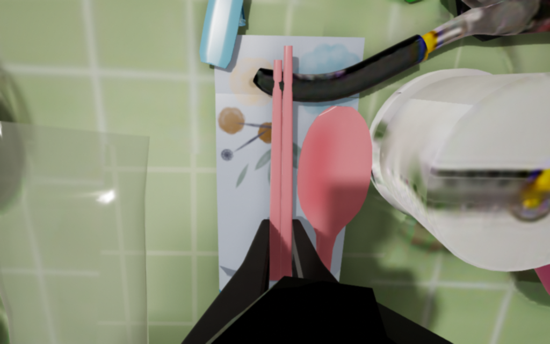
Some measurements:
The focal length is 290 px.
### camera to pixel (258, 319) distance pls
Relative to the camera, pixel (258, 319) sits at a depth of 0.8 inches.

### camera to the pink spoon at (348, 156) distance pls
Relative to the camera, the pink spoon at (348, 156) sits at a depth of 5.1 inches.

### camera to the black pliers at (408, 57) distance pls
Relative to the camera, the black pliers at (408, 57) sits at a depth of 4.3 inches.

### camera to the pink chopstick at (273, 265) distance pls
Relative to the camera, the pink chopstick at (273, 265) sits at a depth of 5.4 inches.

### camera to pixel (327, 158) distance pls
Relative to the camera, pixel (327, 158) sits at a depth of 5.1 inches.

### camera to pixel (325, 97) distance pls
Relative to the camera, pixel (325, 97) sits at a depth of 4.5 inches.

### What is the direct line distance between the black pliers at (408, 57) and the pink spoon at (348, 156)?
As the crow flies, the black pliers at (408, 57) to the pink spoon at (348, 156) is 1.7 inches.

